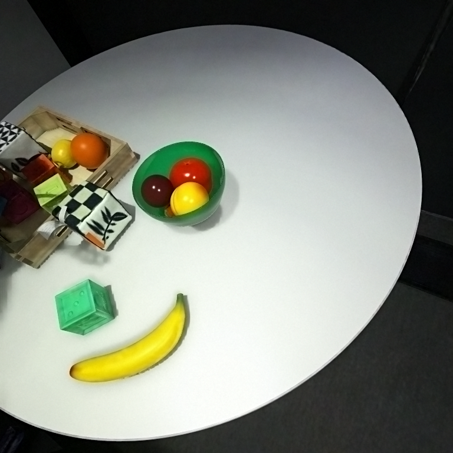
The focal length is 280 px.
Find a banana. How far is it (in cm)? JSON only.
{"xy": [129, 357], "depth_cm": 36.7}
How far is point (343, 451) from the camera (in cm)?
87.4
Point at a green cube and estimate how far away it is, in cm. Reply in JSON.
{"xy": [90, 298], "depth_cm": 39.7}
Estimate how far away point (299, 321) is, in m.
0.389
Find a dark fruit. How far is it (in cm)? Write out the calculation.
Location: (155, 187)
Endpoints: (151, 206), (162, 175)
Apparent size = √((162 − 151)² + (206 − 175)²) = 33 px
Actual size ≈ 5.3 cm
Distance from the camera = focal length × actual size / apparent size = 280 × 5.3 / 33 = 45.0 cm
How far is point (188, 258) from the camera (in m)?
0.463
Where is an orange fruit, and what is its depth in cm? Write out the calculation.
Location: (88, 146)
Endpoints: (76, 162), (100, 138)
Apparent size = √((100 − 76)² + (162 − 138)²) = 34 px
Actual size ≈ 6.8 cm
Distance from the camera = focal length × actual size / apparent size = 280 × 6.8 / 34 = 56.0 cm
